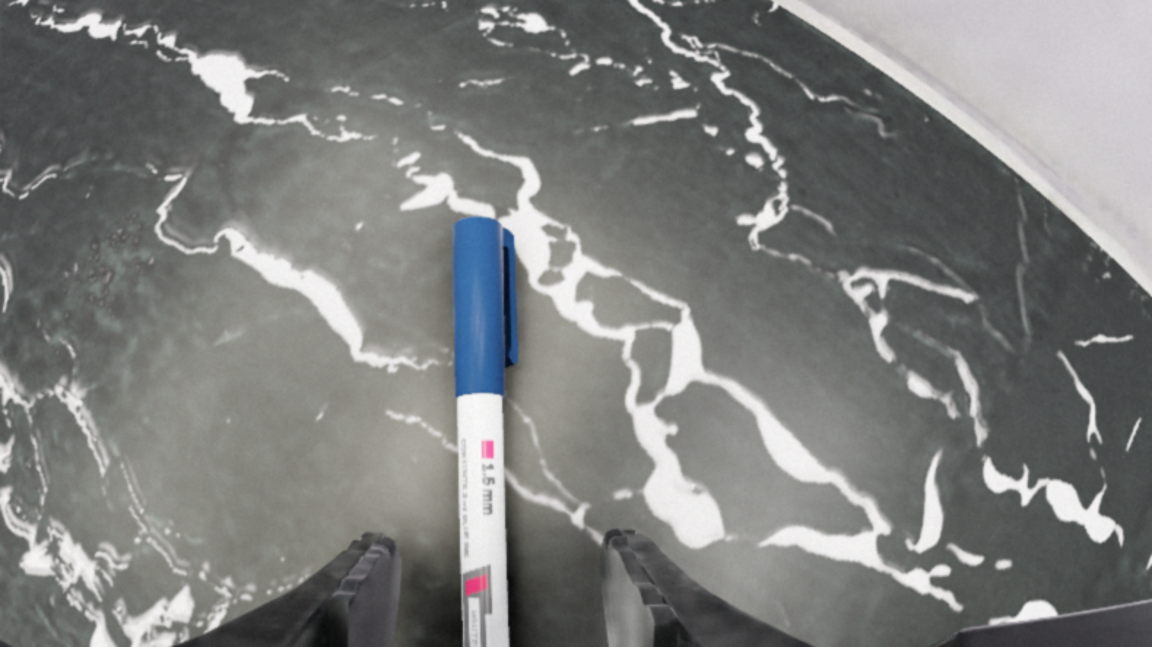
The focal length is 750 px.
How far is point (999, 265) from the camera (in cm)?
18.2
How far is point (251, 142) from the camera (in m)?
0.178
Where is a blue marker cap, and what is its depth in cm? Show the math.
Position in the image: (488, 354)
Opposite edges: (483, 216), (486, 394)
Size in the image = √((486 - 483)² + (394 - 216)²) = 178 px
True size ≈ 4.1 cm
Depth = focal length · true size / size in the image = 750 · 4.1 / 178 = 17.3 cm
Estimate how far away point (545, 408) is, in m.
0.170
